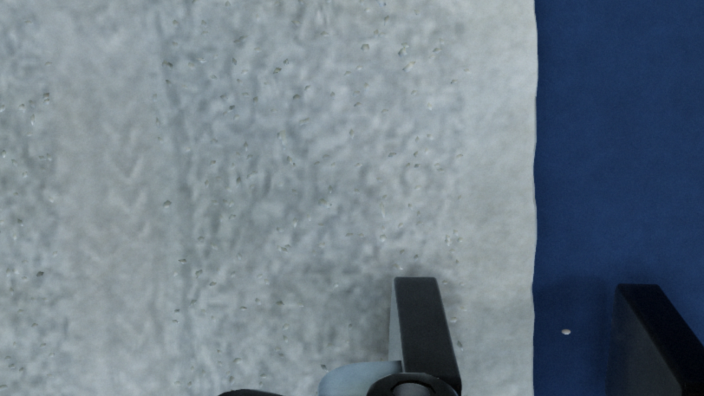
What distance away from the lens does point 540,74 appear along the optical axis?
0.553 feet

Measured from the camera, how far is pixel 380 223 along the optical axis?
0.172 m

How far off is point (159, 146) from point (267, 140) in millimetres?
18

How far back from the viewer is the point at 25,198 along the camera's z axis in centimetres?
16.7

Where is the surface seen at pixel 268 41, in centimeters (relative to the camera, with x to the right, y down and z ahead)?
(-1.3, -2.5, 16.0)

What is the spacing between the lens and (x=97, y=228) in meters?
0.170

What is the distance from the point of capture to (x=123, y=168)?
0.554ft

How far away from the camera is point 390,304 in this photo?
17.6cm

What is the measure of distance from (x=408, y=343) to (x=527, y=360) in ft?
0.148

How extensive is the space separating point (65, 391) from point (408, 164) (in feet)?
0.237

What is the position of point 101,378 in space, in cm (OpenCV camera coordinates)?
(-4.4, 3.2, 17.7)

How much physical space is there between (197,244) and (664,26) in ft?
0.284

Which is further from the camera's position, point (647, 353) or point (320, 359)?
point (320, 359)

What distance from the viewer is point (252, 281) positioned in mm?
174

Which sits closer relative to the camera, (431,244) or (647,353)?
(647,353)

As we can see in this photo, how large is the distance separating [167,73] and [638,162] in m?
0.081

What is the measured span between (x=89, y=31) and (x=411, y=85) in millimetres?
52

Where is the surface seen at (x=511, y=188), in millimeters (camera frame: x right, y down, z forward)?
(27, -2, 172)

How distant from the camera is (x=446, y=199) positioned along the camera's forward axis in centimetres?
17.2

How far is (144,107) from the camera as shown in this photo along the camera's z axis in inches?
6.54
